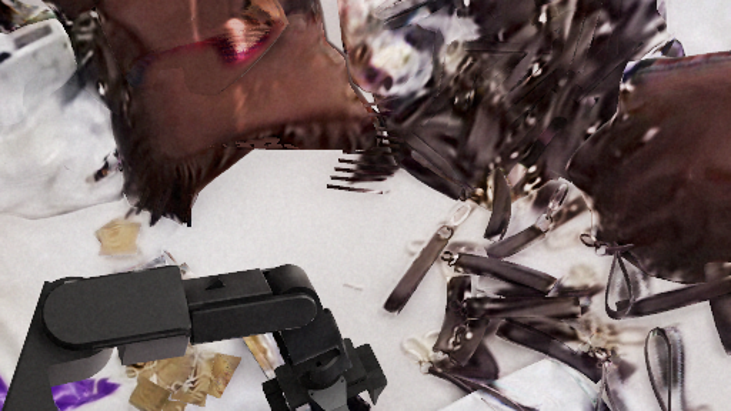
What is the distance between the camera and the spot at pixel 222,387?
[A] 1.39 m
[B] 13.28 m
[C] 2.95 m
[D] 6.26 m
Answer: C
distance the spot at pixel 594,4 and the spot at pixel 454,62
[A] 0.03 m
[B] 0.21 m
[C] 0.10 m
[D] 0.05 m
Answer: B
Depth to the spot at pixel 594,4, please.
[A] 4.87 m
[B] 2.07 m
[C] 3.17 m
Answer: C
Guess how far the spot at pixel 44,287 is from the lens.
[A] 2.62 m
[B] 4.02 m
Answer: A
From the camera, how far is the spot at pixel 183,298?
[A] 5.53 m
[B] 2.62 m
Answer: B
